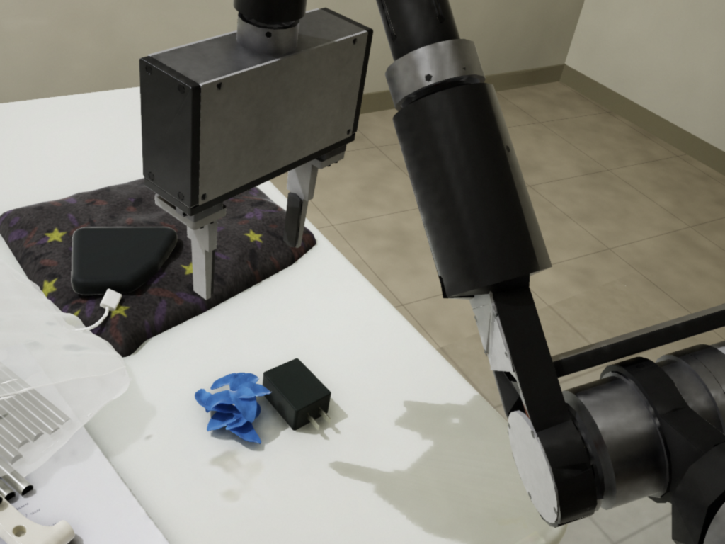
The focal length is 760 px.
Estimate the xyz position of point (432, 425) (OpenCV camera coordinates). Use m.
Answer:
(0.062, 0.137, 0.683)

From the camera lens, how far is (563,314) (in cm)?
212.8

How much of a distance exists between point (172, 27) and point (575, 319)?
1.48 meters

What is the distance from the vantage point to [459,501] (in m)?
0.62

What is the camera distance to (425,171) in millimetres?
363

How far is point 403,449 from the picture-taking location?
0.66m

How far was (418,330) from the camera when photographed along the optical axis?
1984 mm

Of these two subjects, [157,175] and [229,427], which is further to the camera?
[229,427]

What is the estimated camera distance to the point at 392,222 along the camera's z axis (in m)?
2.38

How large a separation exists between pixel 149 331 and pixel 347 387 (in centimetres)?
19.3

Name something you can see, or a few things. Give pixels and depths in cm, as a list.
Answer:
- silver tube (13, 478): 55.5 cm
- blue toy (241, 393): 63.7 cm
- black block (288, 382): 66.2 cm
- white charging cable (108, 299): 70.4 cm

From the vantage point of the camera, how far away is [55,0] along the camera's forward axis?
209.3 centimetres

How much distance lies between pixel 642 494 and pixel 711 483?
0.07 m

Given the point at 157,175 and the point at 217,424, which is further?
the point at 217,424

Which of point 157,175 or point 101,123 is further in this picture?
point 101,123

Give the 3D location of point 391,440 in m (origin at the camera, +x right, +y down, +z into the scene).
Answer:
(0.025, 0.146, 0.662)

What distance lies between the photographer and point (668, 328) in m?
0.37

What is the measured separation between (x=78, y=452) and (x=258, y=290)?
0.27 metres
